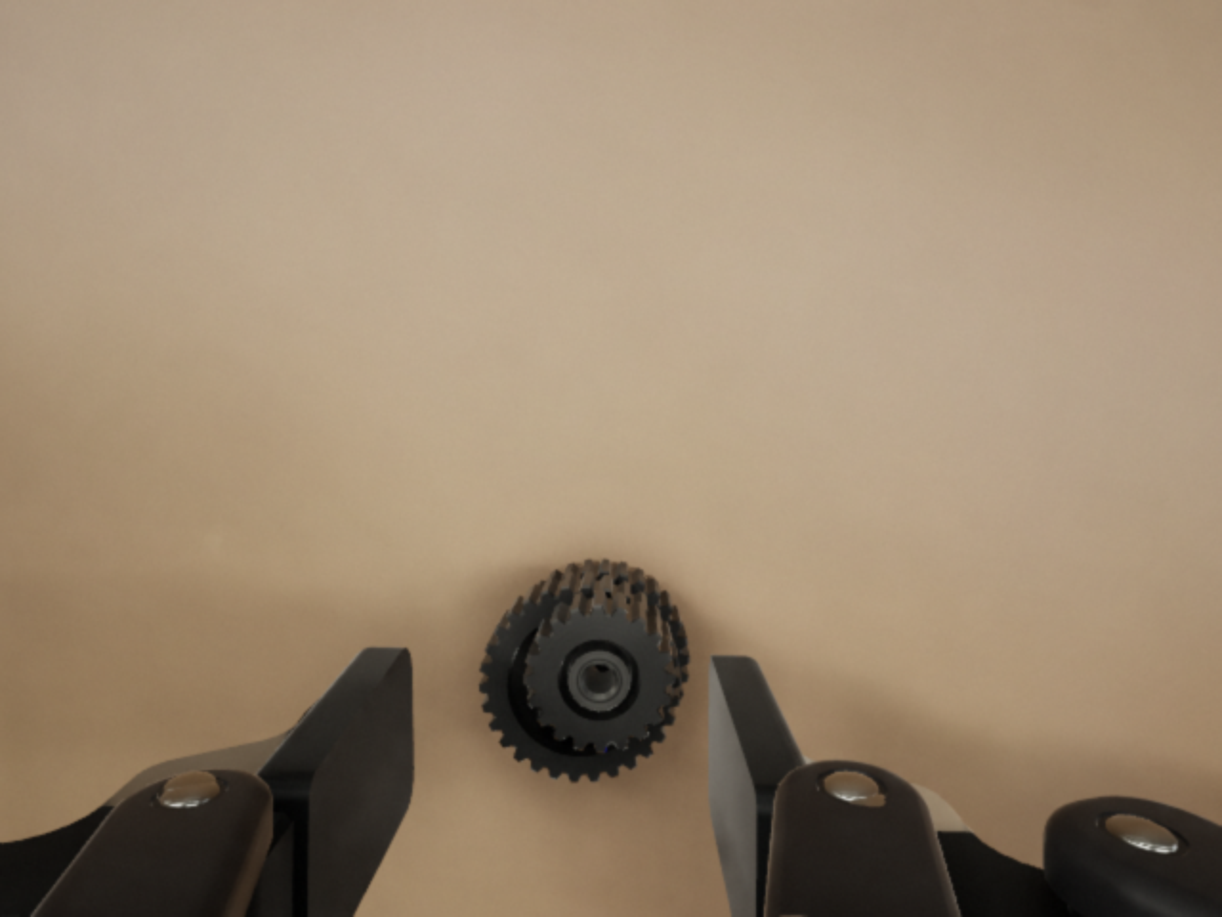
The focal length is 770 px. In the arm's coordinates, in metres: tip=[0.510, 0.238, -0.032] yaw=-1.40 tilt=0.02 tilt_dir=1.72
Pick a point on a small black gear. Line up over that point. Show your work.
Small black gear: pixel (569, 635)
Spot straight below the gripper: (564, 704)
Offset right in the image ≈ 0.001 m
Offset up in the image ≈ 0.011 m
Image right, in the arm's axes = (cos(yaw), sin(yaw)) = (cos(-1.40), sin(-1.40)) = (0.170, -0.985)
Image up, in the arm's axes = (-sin(yaw), cos(yaw)) = (0.985, 0.170)
Move = offset right × image right + offset up × image up = 0.001 × (0.170, -0.985) + 0.011 × (0.985, 0.170) = (0.011, 0.001) m
New position = tip + move = (0.510, 0.238) + (0.011, 0.001) = (0.521, 0.239) m
Length of the move = √(0.011² + 0.001²) = 0.011 m
Lined up before moving (within 0.02 m)? 0.011 < 0.02, so yes
